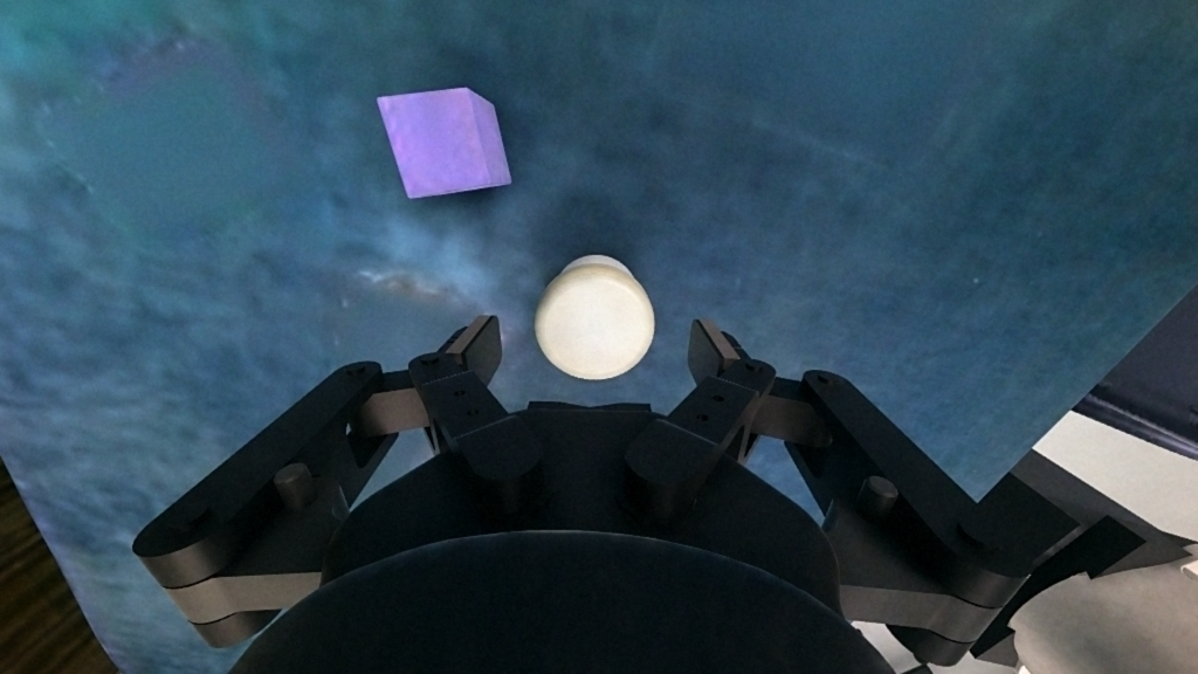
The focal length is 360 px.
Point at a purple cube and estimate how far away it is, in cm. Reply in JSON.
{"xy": [467, 141], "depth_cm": 14.3}
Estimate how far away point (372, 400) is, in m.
0.099
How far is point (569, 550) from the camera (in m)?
0.027
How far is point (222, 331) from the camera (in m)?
0.218
